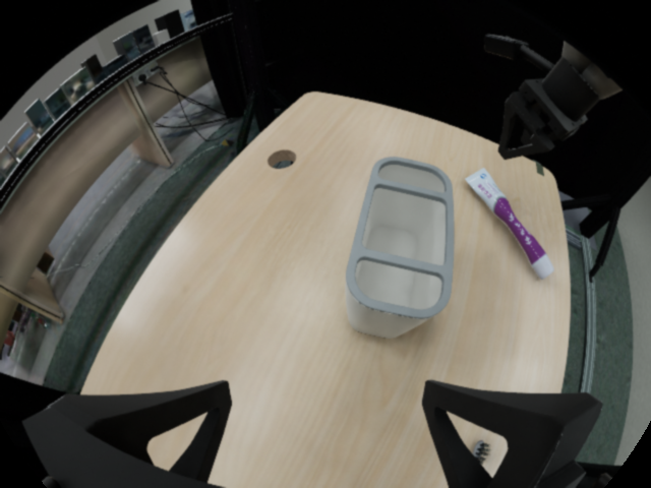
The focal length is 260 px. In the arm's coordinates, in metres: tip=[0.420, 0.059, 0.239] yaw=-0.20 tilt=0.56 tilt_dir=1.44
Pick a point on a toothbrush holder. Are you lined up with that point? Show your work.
Toothbrush holder: at (415, 283)
Going straight down, the gripper lands at: (332, 387)
Offset right in the image ≈ 0.095 m
Offset up in the image ≈ 0.109 m
Image right, in the arm's axes = (cos(yaw), sin(yaw)) = (cos(-0.20), sin(-0.20)) = (0.980, -0.199)
Image up, in the arm's axes = (-sin(yaw), cos(yaw)) = (0.199, 0.980)
Move = offset right * image right + offset up * image up = 0.095 * (0.980, -0.199) + 0.109 * (0.199, 0.980) = (0.115, 0.088) m
Goal = tip + move = (0.420, 0.059) + (0.115, 0.088) = (0.535, 0.147) m
Distance to move = sqrt(0.115^2 + 0.088^2) = 0.145 m
Lined up (within 0.02 m)? 0.145 >= 0.02, so no
